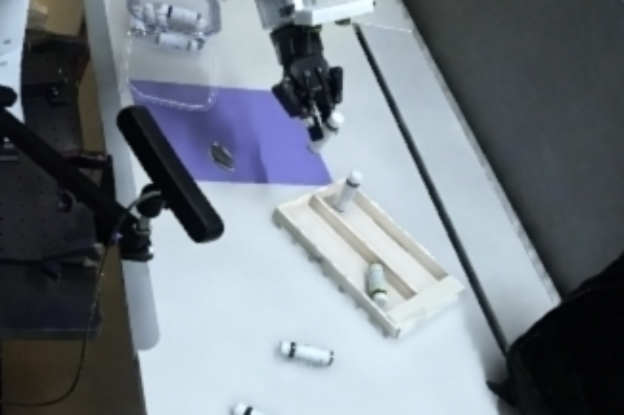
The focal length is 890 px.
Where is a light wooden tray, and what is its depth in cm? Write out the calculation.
Pixel: (376, 238)
Edges: (308, 193), (432, 317)
Apparent span = √((432 − 308)² + (317 − 193)²) = 175 px
True span ≈ 29.5 cm
Depth = focal length × true span / apparent span = 890 × 29.5 / 175 = 150.0 cm
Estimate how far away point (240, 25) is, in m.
1.829
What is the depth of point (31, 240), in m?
1.228
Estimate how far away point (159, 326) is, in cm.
124.8
